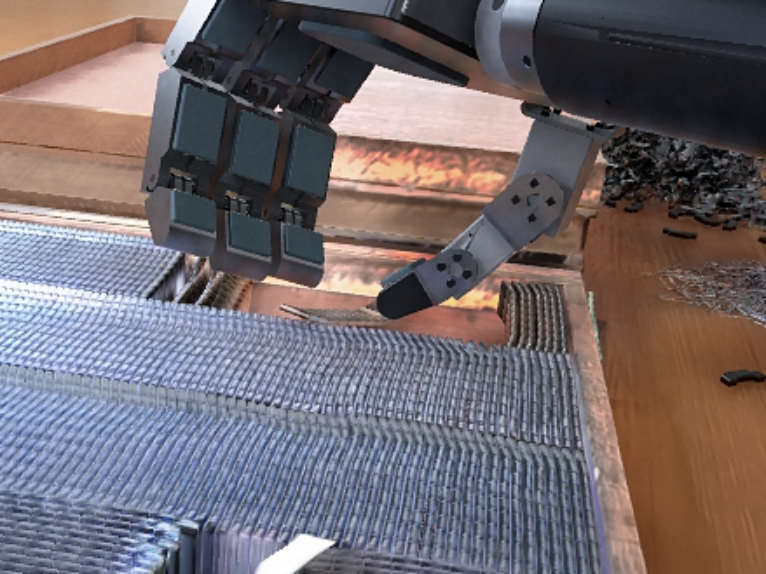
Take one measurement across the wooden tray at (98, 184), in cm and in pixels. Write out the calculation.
True size ≈ 2.6 cm
Edges: (17, 198), (22, 153)
Size in pixels = √((22 − 17)² + (198 − 153)²) = 45 px
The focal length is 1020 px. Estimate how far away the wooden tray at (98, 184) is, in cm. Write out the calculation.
Distance = focal length × true size / size in pixels = 1020 × 2.6 / 45 = 58.9 cm
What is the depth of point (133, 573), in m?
0.28
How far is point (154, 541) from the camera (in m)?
0.30
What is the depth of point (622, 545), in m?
0.31
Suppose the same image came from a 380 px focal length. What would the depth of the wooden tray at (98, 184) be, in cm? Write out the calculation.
Distance = focal length × true size / size in pixels = 380 × 2.6 / 45 = 22.0 cm
